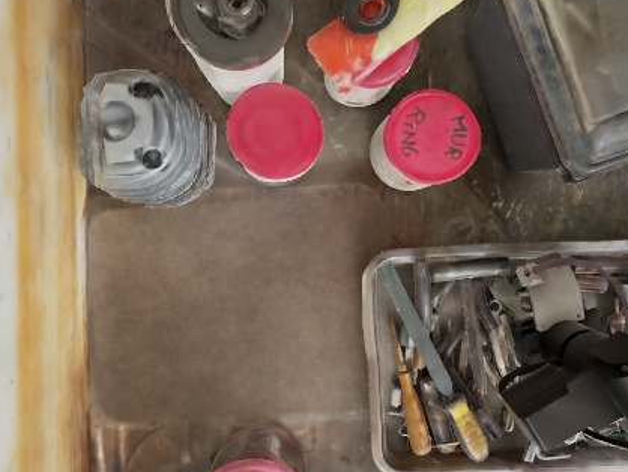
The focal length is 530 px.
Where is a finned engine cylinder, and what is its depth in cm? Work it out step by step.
Pixel: (150, 163)
Edge pixels: (76, 134), (216, 142)
Apparent span = √((216 - 76)² + (142 - 134)²) = 140 px
True span ≈ 14.5 cm
Depth = focal length · true span / apparent span = 530 · 14.5 / 140 = 54.9 cm
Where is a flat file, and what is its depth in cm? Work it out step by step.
Pixel: (471, 435)
Edge pixels: (384, 263), (482, 459)
Apparent span = √((482 - 384)² + (459 - 263)²) = 219 px
True span ≈ 27.2 cm
Depth = focal length · true span / apparent span = 530 · 27.2 / 219 = 65.8 cm
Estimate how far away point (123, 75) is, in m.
0.517
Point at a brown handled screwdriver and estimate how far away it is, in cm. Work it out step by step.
Pixel: (415, 414)
Edge pixels: (388, 311), (423, 453)
Apparent span = √((423 - 388)² + (453 - 311)²) = 146 px
True span ≈ 18.3 cm
Depth = focal length · true span / apparent span = 530 · 18.3 / 146 = 66.4 cm
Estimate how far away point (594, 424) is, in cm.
46.6
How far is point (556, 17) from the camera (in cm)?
48.4
